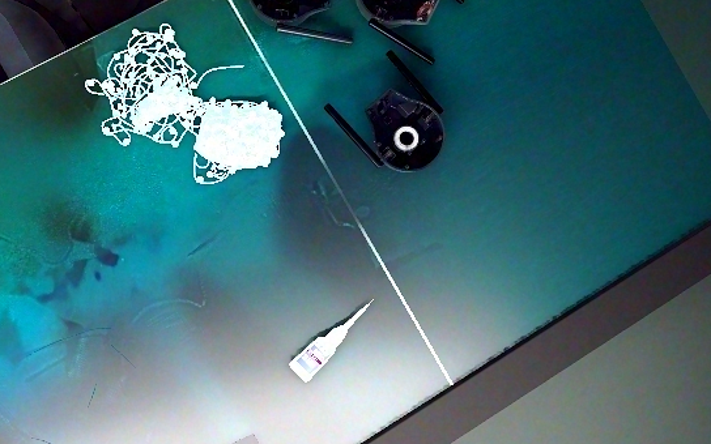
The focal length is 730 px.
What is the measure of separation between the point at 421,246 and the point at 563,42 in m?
0.45

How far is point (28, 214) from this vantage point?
117.8cm

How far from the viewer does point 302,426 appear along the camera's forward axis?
3.962ft

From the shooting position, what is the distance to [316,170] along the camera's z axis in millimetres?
1230

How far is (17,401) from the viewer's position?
1.16 meters

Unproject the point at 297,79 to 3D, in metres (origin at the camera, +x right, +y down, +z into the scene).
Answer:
(-0.098, -0.242, 1.233)

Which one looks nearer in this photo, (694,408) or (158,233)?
(158,233)

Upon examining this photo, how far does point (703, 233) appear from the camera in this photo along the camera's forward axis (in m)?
1.27

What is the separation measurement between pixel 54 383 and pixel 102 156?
0.37 m

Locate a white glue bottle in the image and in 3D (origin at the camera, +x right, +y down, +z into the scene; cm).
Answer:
[326, 345], at (-4.8, 20.0, 119.4)

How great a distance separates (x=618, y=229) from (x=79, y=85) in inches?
37.28

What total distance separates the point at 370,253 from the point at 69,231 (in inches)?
19.12

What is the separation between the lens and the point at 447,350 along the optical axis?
48.76 inches

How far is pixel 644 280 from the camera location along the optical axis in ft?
4.12

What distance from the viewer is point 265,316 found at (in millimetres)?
1210

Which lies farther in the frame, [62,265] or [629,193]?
[629,193]

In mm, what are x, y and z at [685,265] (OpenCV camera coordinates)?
(577, 77, 1264)

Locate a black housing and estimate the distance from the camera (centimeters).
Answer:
(433, 141), 123.9 centimeters
